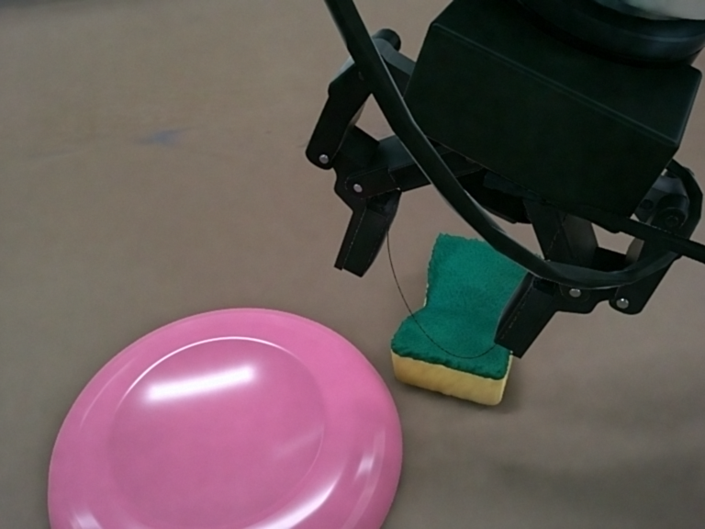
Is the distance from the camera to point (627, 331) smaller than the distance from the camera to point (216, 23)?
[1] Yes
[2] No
[1] Yes
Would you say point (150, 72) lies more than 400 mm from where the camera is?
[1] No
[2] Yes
[2] Yes
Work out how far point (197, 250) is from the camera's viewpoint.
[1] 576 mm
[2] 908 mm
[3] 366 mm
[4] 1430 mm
[1] 576 mm
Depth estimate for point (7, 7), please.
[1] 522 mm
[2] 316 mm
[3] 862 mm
[3] 862 mm
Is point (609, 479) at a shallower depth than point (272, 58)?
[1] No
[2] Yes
[2] Yes
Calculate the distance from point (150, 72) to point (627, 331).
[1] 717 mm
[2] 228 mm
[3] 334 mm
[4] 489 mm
[4] 489 mm
